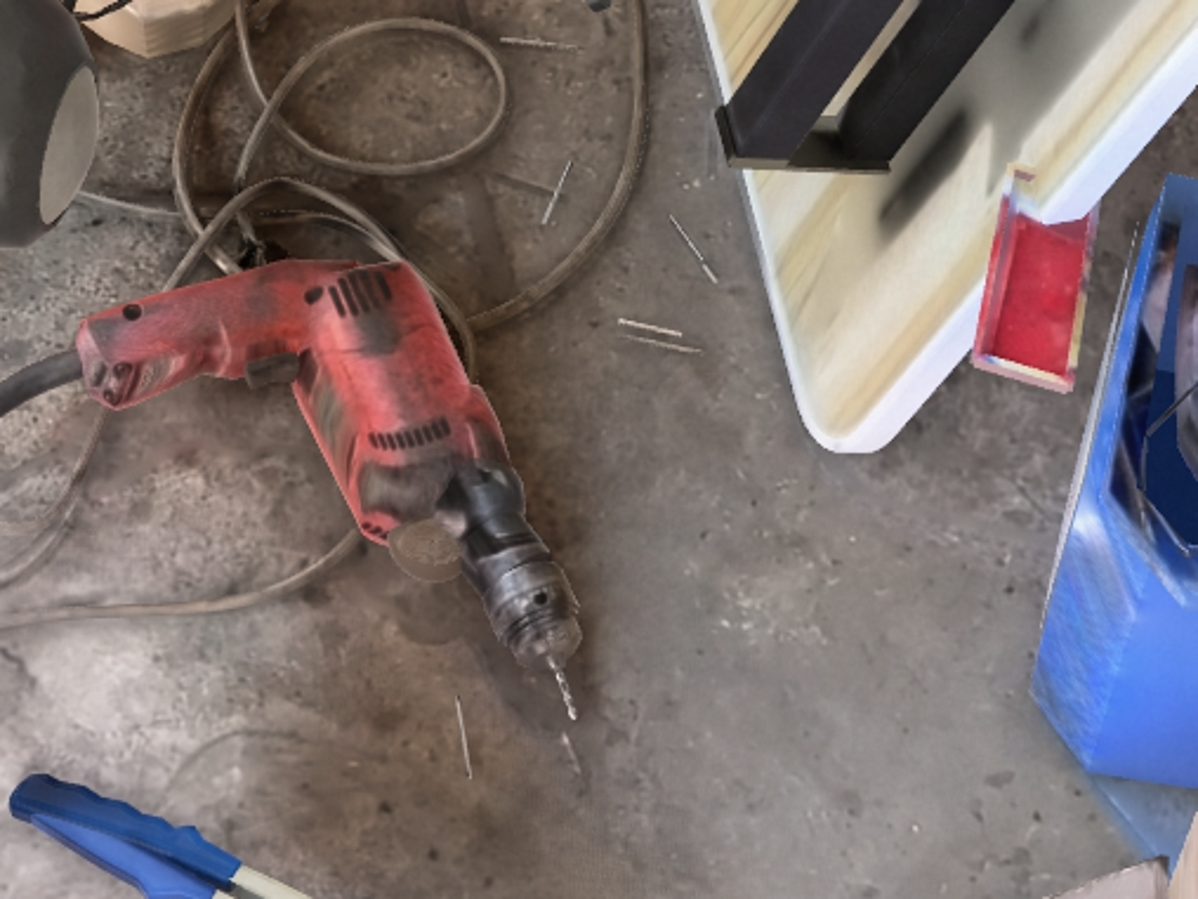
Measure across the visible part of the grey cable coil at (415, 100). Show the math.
Physical size ≈ 13.6 cm
Endpoints: (257, 99), (509, 102)
Size in pixels = √((509 - 257)² + (102 - 99)²) = 252 px
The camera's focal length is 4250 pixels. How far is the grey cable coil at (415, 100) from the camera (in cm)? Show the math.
Depth = focal length × physical size / size in pixels = 4250 × 13.6 / 252 = 229.4 cm
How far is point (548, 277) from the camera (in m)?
2.247
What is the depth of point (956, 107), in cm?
206.2
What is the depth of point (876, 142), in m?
2.103
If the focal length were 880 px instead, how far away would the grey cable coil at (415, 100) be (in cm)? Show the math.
Depth = focal length × physical size / size in pixels = 880 × 13.6 / 252 = 47.5 cm
